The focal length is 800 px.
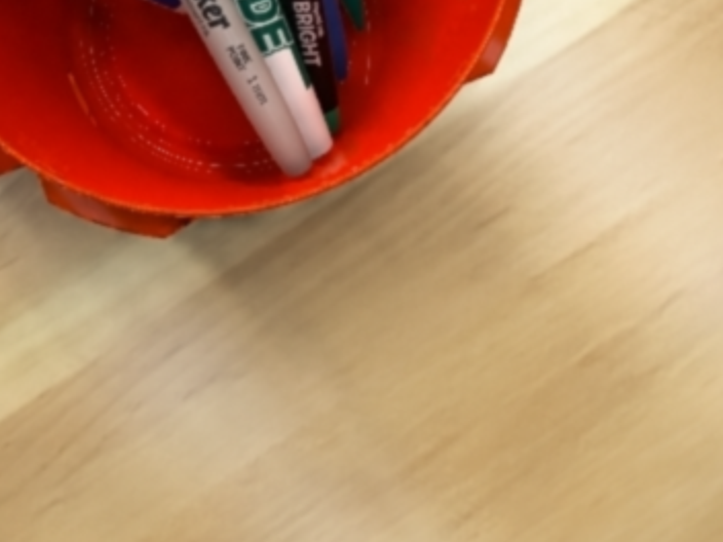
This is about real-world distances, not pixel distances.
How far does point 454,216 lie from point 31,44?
0.136 m

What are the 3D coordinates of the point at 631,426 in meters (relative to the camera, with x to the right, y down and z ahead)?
(0.075, 0.044, 0.253)

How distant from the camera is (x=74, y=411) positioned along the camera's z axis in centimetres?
23.7

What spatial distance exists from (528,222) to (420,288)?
0.125 ft

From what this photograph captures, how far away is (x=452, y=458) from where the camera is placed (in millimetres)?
248

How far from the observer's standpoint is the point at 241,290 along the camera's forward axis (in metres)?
0.244

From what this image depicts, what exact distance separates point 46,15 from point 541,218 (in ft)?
0.529

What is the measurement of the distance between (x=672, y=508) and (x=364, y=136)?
0.450 feet

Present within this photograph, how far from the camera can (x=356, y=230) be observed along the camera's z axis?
0.814 feet

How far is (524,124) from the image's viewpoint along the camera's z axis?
255 millimetres

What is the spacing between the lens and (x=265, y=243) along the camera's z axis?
0.245 m

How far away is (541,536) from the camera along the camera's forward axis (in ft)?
0.817

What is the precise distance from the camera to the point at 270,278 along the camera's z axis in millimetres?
245

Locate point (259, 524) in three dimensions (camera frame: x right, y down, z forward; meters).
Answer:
(-0.031, 0.074, 0.241)

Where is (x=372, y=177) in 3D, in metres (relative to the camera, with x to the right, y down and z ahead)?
(0.003, -0.029, 0.250)

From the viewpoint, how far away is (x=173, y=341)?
241 mm
